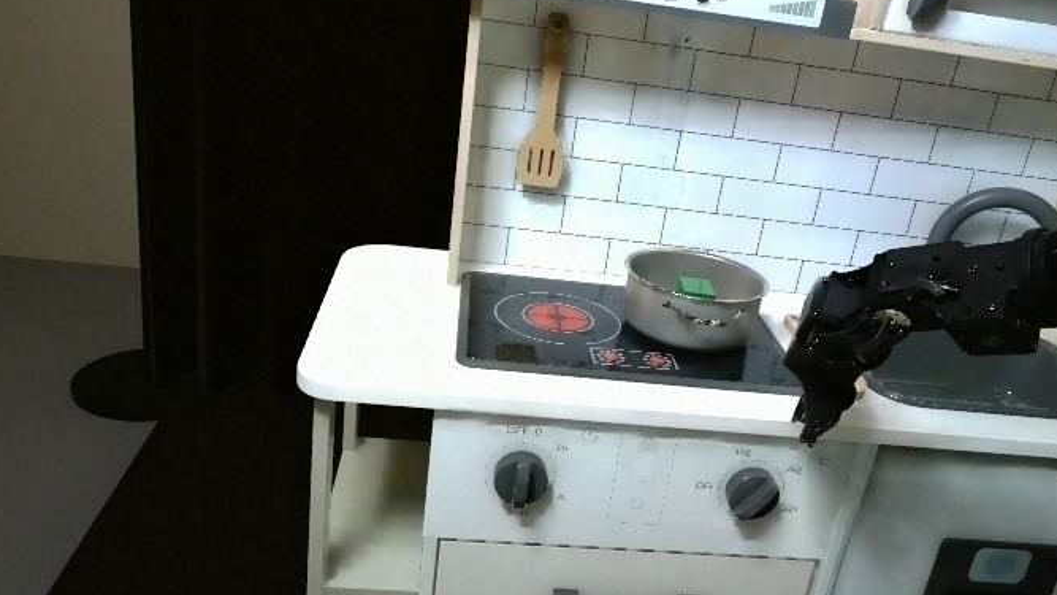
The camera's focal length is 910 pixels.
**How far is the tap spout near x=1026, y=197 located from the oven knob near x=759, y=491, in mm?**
404 mm

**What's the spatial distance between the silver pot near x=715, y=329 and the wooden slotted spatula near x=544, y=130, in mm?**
240 mm

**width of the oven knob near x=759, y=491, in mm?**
39 mm

